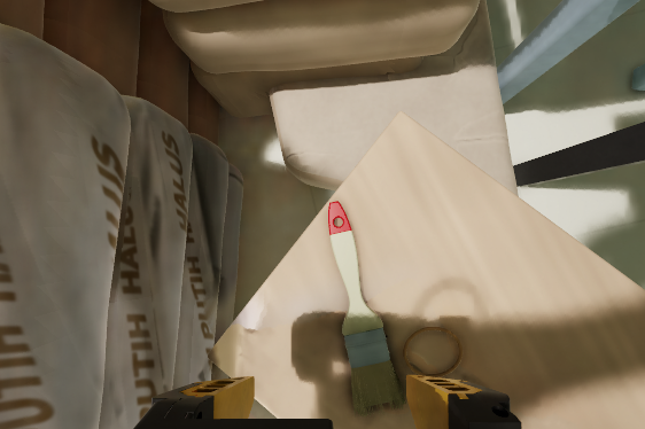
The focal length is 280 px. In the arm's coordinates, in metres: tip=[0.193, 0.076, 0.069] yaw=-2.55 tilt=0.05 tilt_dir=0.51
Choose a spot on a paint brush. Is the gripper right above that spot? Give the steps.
Paint brush: at (371, 345)
Where the gripper would land: (335, 331)
Offset right in the picture ≈ 0.032 m
Offset up in the picture ≈ -0.007 m
Picture right, in the arm's axes = (cos(yaw), sin(yaw)) = (cos(-2.55), sin(-2.55)) = (-0.830, -0.558)
Picture up, in the arm's axes = (-sin(yaw), cos(yaw)) = (0.558, -0.830)
Move = offset right · picture right + offset up · picture up = 0.032 · (-0.830, -0.558) + (-0.007) · (0.558, -0.830) = (-0.030, -0.012) m
Target = tip + move = (0.193, 0.076) + (-0.030, -0.012) = (0.163, 0.064) m
Distance to move = √((-0.030)² + (-0.012)²) = 0.032 m
Lined up (within 0.02 m)? 0.032 ≥ 0.02, so no
